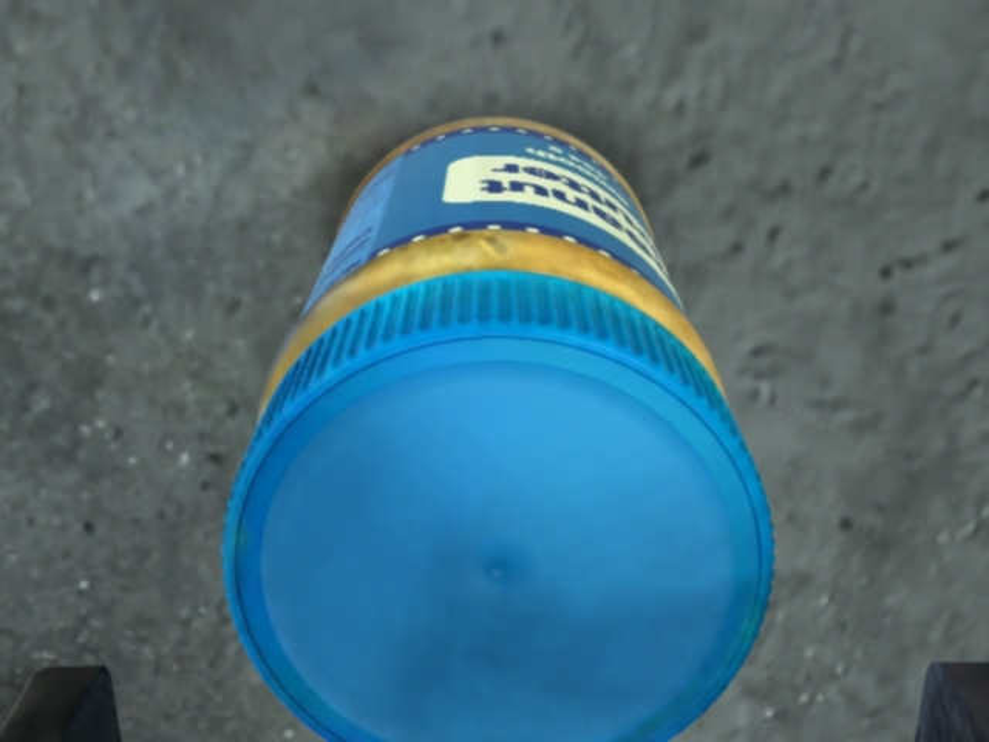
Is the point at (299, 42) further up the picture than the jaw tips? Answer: Yes.
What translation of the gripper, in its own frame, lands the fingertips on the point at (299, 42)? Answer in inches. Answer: Roughly 1.8 inches to the left, 2.3 inches up and 5.5 inches forward.
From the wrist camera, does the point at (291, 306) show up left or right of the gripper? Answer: Left, as far as I can tell.
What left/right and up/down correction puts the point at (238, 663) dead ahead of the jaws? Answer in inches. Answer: Approximately 2.9 inches to the left and 4.2 inches down.
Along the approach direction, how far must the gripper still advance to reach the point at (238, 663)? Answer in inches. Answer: 5.6 inches.
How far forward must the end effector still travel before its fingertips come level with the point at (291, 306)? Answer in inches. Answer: About 5.5 inches along the axis.
